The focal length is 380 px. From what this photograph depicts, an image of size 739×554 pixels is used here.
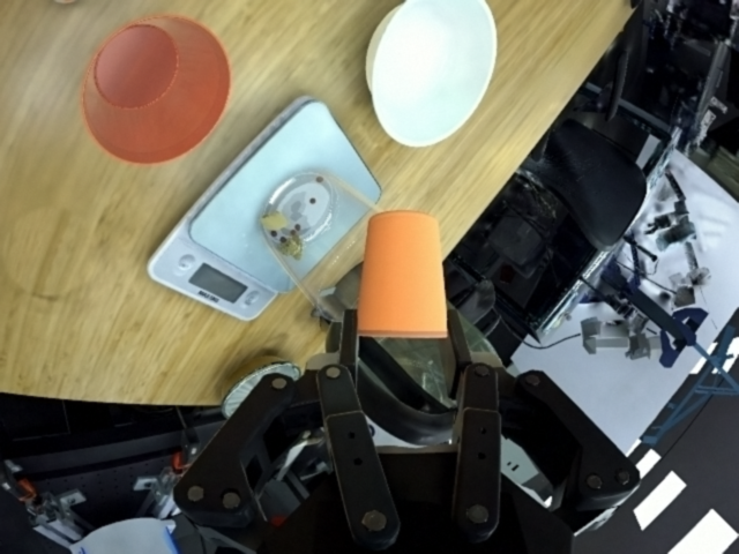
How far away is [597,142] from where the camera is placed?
1.078m

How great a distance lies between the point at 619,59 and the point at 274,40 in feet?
3.295

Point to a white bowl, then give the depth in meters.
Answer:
[434, 47], 0.328 meters

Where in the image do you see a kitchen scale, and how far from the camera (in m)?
(228, 227), 0.290 m

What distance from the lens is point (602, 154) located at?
1.058 metres

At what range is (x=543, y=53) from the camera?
449mm

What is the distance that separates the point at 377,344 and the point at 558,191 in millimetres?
722

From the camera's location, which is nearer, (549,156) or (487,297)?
(549,156)

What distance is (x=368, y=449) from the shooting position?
0.097 meters

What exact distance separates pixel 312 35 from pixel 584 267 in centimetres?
172.9

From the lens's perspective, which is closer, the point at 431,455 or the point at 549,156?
the point at 431,455

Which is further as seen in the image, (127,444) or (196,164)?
(127,444)

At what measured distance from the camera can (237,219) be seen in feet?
0.955

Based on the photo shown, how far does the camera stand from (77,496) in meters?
0.360

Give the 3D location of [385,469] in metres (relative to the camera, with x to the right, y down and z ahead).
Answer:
(0.004, 0.054, 0.099)

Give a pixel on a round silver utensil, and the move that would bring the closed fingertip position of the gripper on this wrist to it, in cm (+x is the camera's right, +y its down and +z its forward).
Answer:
(265,360), offset (-14.5, 8.3, 28.7)

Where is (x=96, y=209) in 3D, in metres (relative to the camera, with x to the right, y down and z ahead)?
(-0.200, -0.049, 0.227)

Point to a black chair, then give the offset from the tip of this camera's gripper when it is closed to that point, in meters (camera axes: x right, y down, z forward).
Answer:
(582, 159), offset (0.675, -0.401, 0.890)

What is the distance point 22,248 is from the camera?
0.197 metres

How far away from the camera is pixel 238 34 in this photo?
0.218 m

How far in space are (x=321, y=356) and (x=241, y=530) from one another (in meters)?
0.072

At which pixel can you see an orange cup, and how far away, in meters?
(134, 96), 0.198 meters
